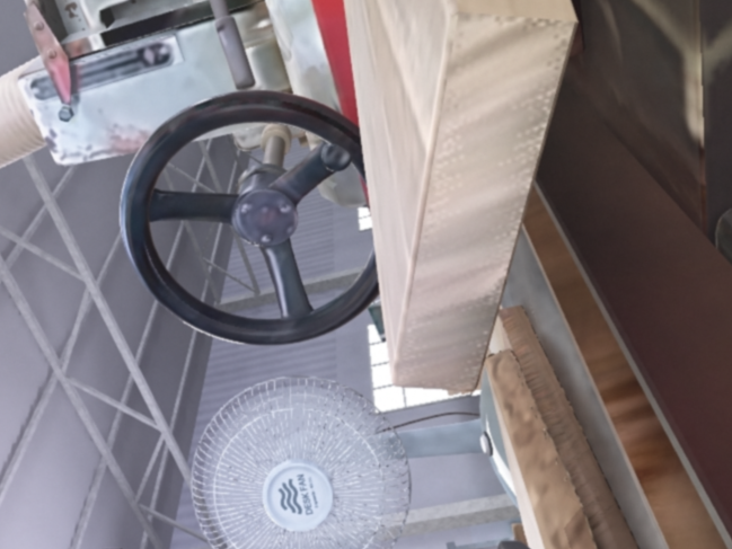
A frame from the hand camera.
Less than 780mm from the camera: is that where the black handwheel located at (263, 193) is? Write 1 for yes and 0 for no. 1
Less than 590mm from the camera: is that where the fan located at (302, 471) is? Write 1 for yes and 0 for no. 0
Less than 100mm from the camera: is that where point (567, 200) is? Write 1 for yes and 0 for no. 0
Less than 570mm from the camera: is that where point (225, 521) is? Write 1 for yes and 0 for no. 0
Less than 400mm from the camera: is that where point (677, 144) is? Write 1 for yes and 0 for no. 1
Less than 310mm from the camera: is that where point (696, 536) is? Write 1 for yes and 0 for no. 1
